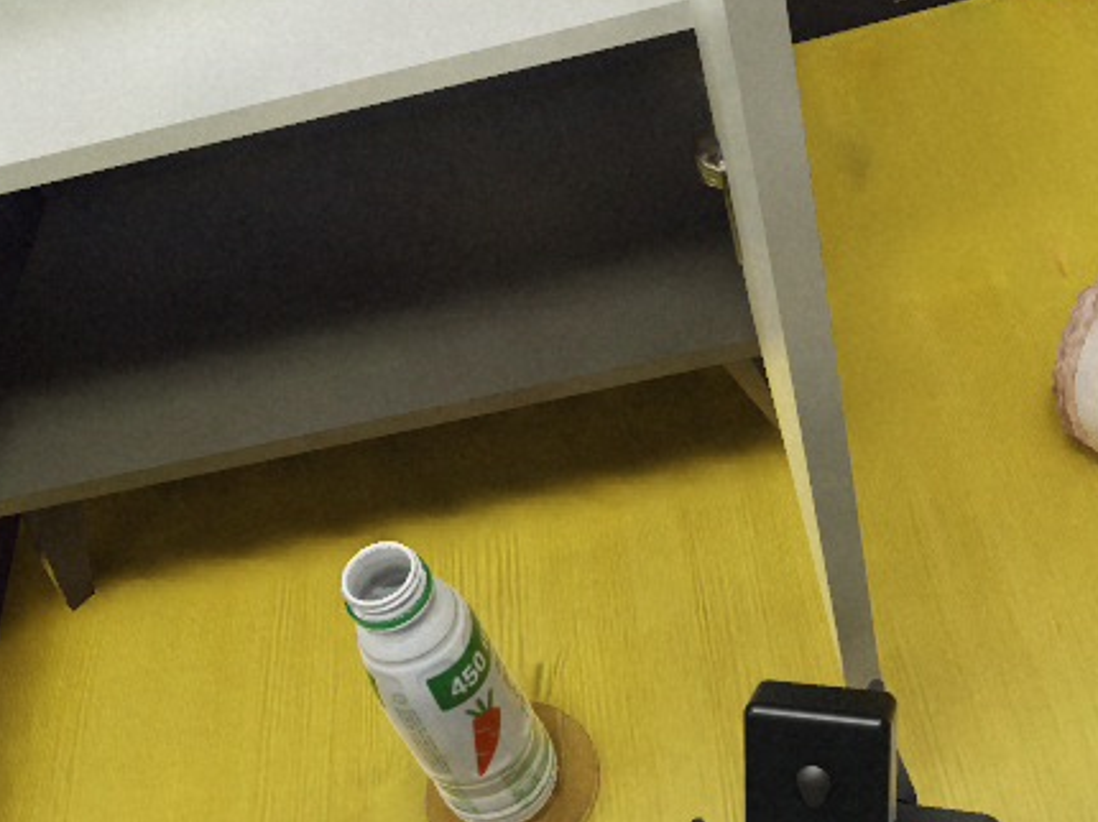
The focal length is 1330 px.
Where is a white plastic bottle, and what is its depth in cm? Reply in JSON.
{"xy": [455, 703], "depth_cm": 61.7}
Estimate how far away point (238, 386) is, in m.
0.797
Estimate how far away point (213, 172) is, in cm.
95.7
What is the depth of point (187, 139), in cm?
63.1
